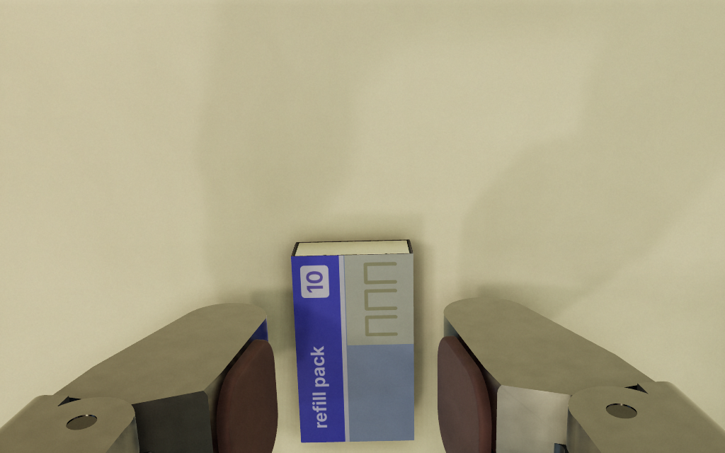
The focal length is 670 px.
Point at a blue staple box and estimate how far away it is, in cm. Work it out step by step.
Pixel: (373, 367)
Opposite edges: (296, 342), (413, 339)
Apparent size = √((413 - 296)² + (342 - 339)²) = 117 px
Real size ≈ 3.1 cm
Depth = focal length · real size / apparent size = 670 · 3.1 / 117 = 17.8 cm
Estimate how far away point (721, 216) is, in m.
0.187
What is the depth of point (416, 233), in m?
0.188
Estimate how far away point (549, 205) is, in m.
0.186
